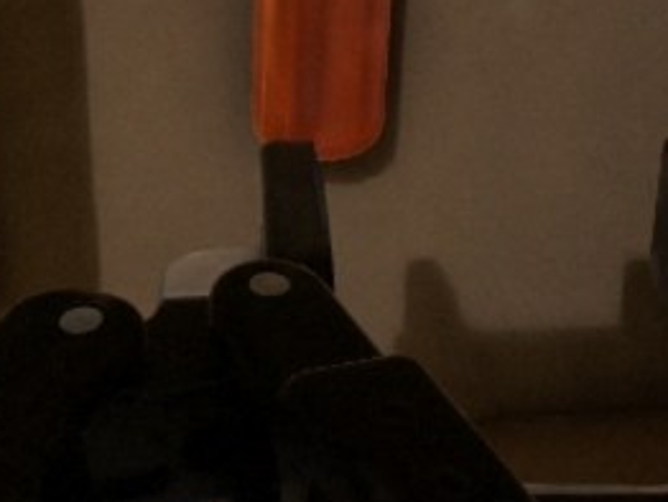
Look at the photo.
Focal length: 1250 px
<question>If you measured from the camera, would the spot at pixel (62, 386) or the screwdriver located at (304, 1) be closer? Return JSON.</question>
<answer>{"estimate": "spot at pixel (62, 386)"}</answer>
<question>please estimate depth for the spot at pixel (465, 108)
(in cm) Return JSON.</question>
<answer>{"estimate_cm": 30.8}</answer>
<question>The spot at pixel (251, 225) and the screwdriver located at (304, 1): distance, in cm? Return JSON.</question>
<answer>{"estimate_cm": 7.4}</answer>
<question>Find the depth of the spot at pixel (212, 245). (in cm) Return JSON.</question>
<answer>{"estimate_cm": 31.8}</answer>
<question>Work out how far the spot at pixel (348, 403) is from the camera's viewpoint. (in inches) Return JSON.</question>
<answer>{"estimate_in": 3.9}</answer>
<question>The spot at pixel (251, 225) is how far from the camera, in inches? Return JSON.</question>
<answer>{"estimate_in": 12.5}</answer>
